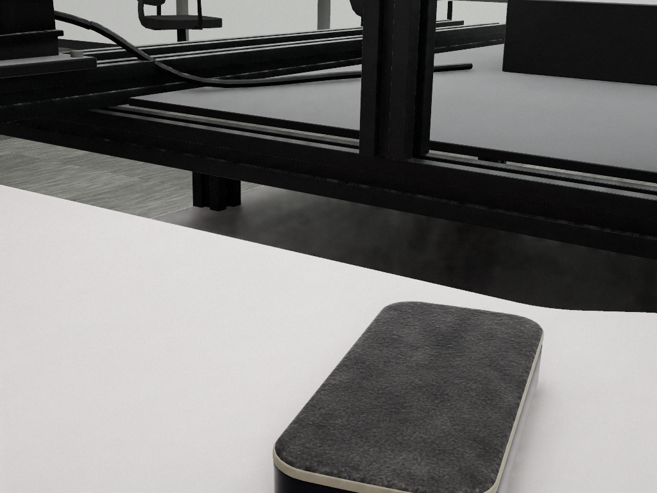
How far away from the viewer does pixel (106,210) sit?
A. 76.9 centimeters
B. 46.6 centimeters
B. 46.6 centimeters
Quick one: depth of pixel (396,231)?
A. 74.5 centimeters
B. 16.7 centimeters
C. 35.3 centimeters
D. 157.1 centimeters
A. 74.5 centimeters
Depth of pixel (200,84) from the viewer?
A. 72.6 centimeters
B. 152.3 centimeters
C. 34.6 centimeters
A. 72.6 centimeters
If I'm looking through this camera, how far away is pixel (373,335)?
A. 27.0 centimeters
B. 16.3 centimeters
A. 27.0 centimeters
